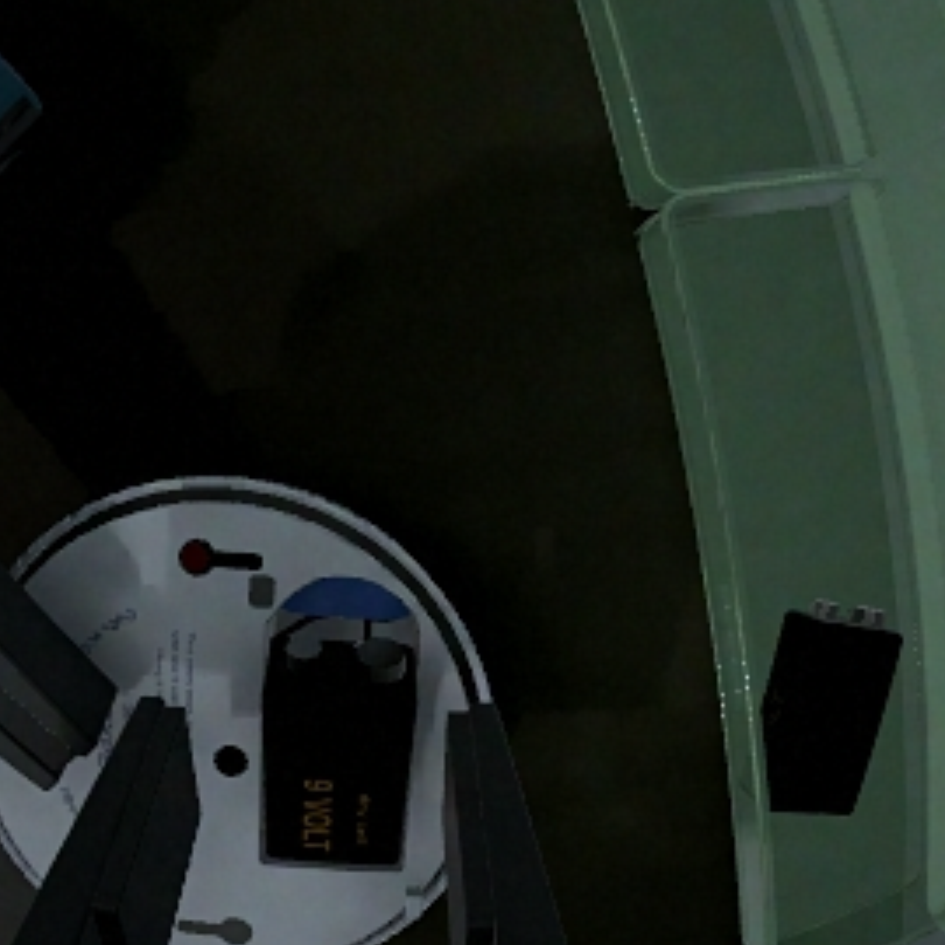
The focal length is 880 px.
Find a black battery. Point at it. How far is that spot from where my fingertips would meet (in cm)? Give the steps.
Where the fingertips would meet: at (317, 767), depth ≈ 12.5 cm
Black battery: at (313, 764), depth ≈ 14.0 cm
Ahead = object depth − fingertip depth = 14.0 − 12.5 = 1.5 cm
Right of the fingertips ≈ -0.2 cm
Down from the fingertips ≈ 0.6 cm
Straight-line distance = √(ahead² + right² + down²) = √(1.5² + (-0.2)² + 0.6²) = 1.6 cm
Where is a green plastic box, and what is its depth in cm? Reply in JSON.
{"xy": [859, 330], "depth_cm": 18.5}
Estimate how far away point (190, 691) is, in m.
0.148
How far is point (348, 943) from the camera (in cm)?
14.9
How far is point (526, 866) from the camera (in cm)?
9.0
